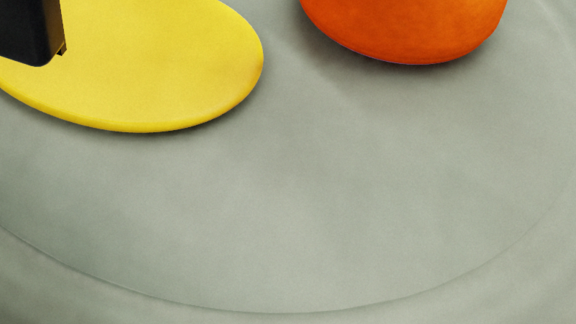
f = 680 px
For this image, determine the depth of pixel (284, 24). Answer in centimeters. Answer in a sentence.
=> The estimated depth of pixel (284, 24) from the camera is 18.0 centimeters.
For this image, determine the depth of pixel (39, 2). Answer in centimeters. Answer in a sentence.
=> The estimated depth of pixel (39, 2) from the camera is 11.3 centimeters.
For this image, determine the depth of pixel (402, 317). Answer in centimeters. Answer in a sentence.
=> The estimated depth of pixel (402, 317) from the camera is 12.8 centimeters.
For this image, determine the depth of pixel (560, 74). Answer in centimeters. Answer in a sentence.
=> The estimated depth of pixel (560, 74) from the camera is 18.1 centimeters.
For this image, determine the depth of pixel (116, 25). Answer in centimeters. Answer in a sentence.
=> The estimated depth of pixel (116, 25) from the camera is 16.6 centimeters.
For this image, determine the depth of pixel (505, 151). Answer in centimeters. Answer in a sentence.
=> The estimated depth of pixel (505, 151) from the camera is 16.0 centimeters.
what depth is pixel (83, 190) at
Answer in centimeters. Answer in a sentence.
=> From where the picture was taken, pixel (83, 190) is about 13.7 centimeters away.
